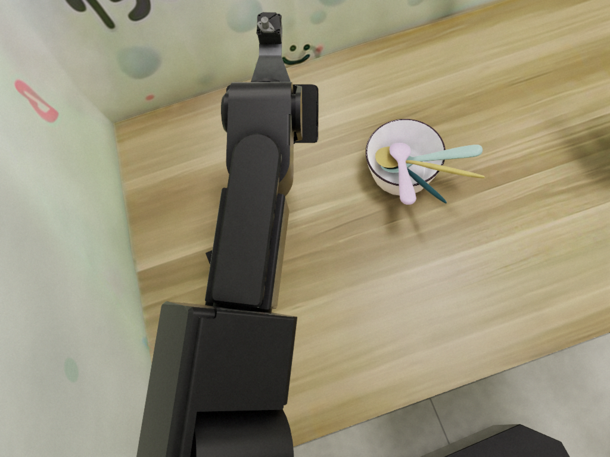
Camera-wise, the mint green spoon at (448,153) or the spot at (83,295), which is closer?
The spot at (83,295).
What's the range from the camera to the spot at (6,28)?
52.7 centimeters.
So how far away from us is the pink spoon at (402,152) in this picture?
69.4 centimeters.
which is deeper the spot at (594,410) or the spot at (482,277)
The spot at (594,410).
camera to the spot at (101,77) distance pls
70.7 centimeters.
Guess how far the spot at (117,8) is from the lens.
60.7 centimeters.
